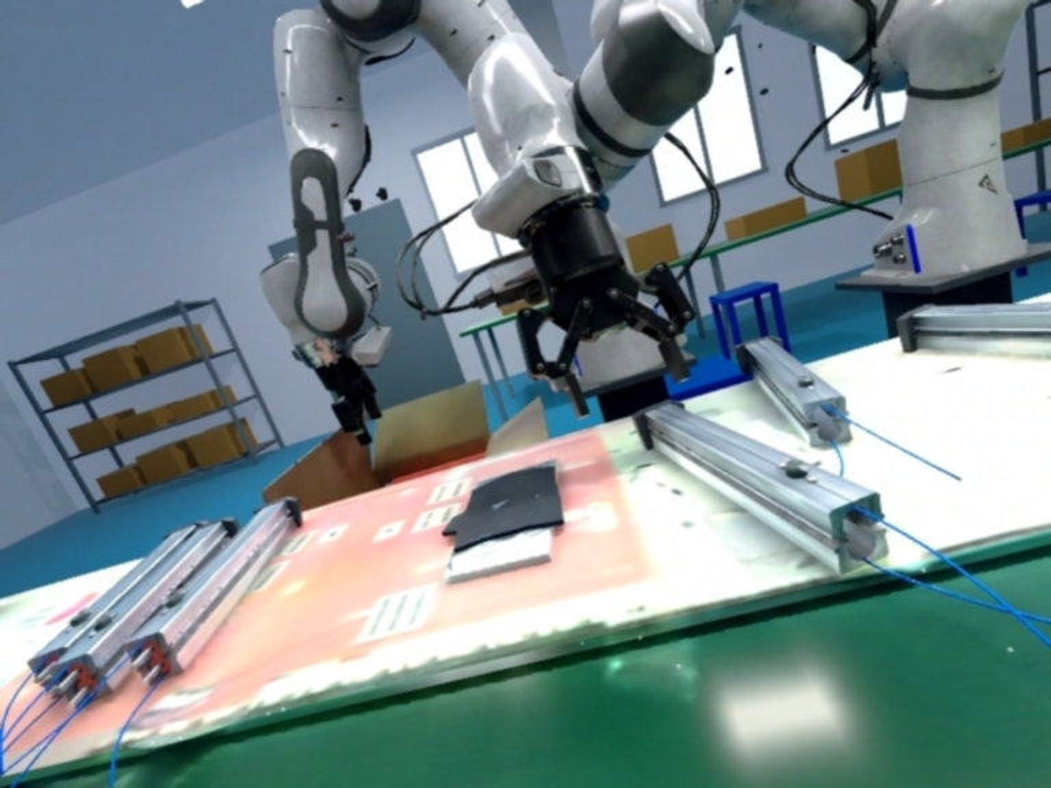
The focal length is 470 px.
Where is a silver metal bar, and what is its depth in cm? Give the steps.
Position in the image: (817, 526)
Endpoints: (822, 560), (868, 488)
Span in pixels = √((868 − 822)² + (560 − 488)²) = 85 px
True span ≈ 4.5 cm
Distance from the camera = focal length × true span ÷ span in pixels = 470 × 4.5 ÷ 85 = 24.9 cm
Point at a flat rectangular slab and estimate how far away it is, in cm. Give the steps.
Position in the image: (493, 557)
Endpoints: (447, 567), (552, 543)
Span in pixels = √((552 − 447)² + (567 − 543)²) = 108 px
True span ≈ 8.2 cm
Distance from the camera = focal length × true span ÷ span in pixels = 470 × 8.2 ÷ 108 = 35.7 cm
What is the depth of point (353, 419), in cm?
83.1
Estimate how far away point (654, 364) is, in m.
0.74
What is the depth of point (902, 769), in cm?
16.2
